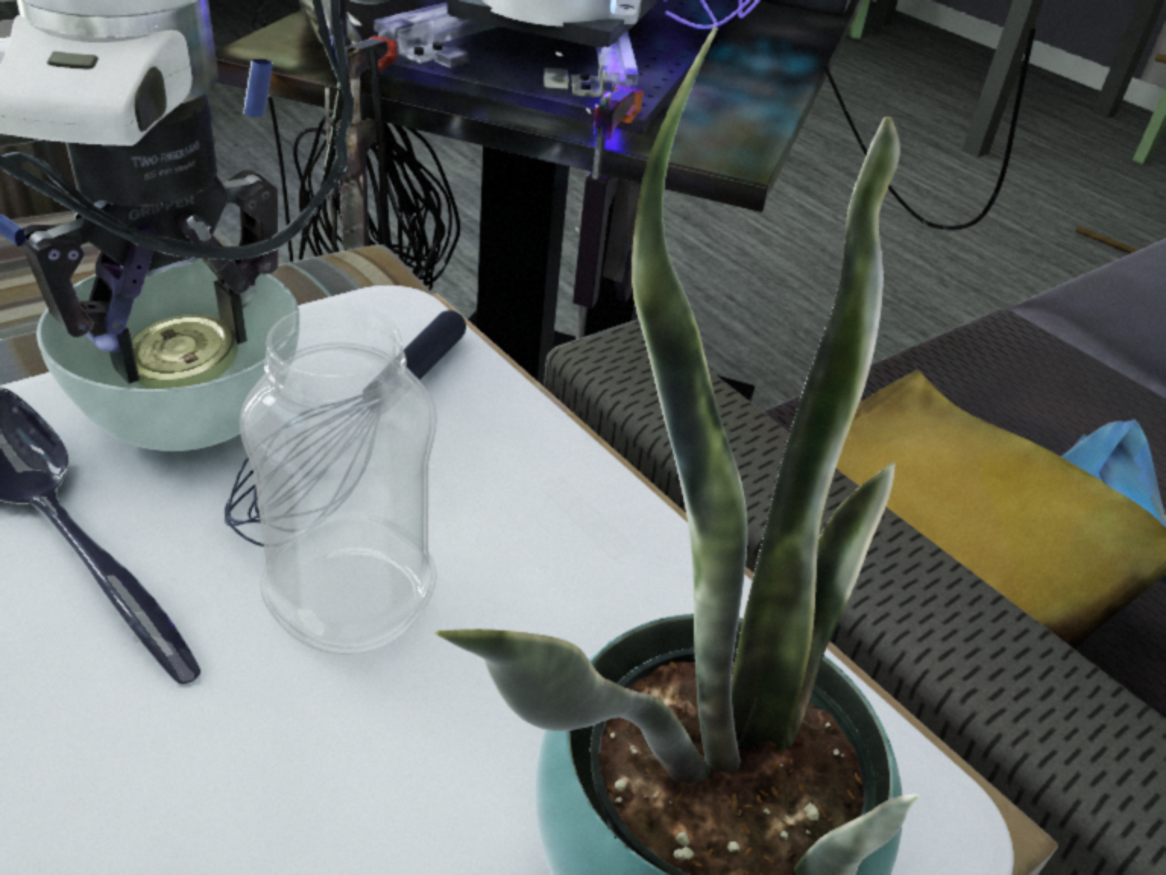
How wide should I open the fingers to get around the clear container at (363, 579)? (in cm) Use a full sentence.
The physical width of the clear container at (363, 579) comes out to 7.9 cm.
how big is the clear container at (363, 579) lengthwise
(in cm) Use a full sentence.
Measured end to end, the clear container at (363, 579) is approximately 17.5 cm.
Please compare the blue cloth at (1134, 468) and the black spoon at (28, 464) and say which is nearer to the camera. Use a full sentence.
Of the blue cloth at (1134, 468) and the black spoon at (28, 464), the lower depth value goes to the black spoon.
Which sits closer to the camera, the black whisk at (431, 344) or the clear container at (363, 579), in this frame? Use a full sentence.
In the depth comparison of the black whisk at (431, 344) and the clear container at (363, 579), the closer one is the clear container.
